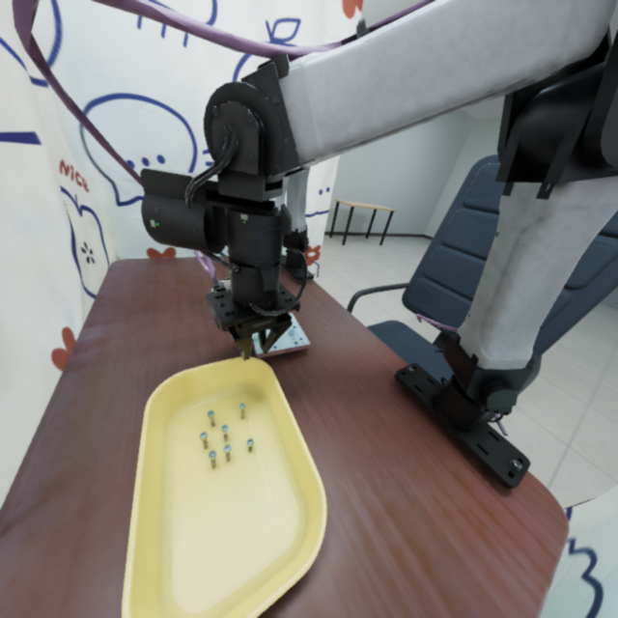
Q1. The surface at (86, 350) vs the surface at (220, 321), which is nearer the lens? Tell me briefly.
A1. The surface at (220, 321).

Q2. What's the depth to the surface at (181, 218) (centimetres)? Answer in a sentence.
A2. The depth is 18.6cm.

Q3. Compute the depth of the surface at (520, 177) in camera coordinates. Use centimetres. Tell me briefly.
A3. Somewhere near 18.4cm.

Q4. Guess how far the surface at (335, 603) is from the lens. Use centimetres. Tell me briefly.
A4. 18.7cm or so.

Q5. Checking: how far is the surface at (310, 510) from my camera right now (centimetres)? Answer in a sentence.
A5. Its depth is about 21.9cm.

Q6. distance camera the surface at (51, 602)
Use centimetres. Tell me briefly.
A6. Estimated at 16.7cm.

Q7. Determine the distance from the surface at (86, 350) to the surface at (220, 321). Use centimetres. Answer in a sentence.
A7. I'd say 35.1cm.

